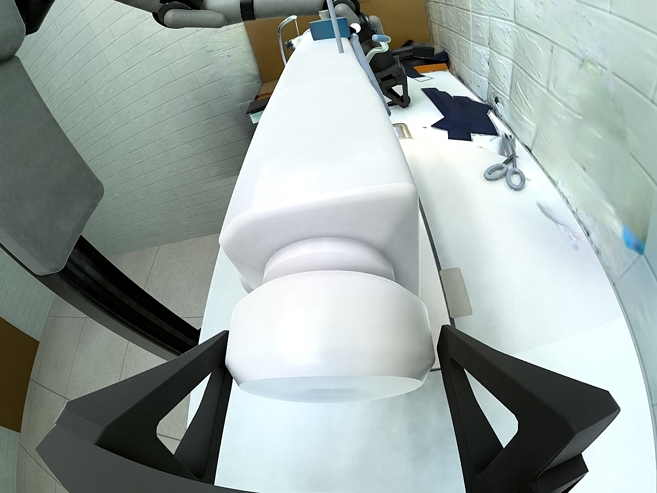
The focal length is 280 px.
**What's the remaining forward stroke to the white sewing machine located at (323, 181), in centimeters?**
1.1 cm

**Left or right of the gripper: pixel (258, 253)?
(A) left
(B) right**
(A)

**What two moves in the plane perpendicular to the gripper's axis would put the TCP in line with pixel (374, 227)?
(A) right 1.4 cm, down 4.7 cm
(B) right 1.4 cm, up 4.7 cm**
(B)

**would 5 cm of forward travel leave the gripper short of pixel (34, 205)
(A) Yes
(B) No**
(A)

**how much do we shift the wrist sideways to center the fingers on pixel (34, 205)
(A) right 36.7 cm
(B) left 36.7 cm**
(B)

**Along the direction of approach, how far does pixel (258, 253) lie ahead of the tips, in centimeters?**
1.7 cm

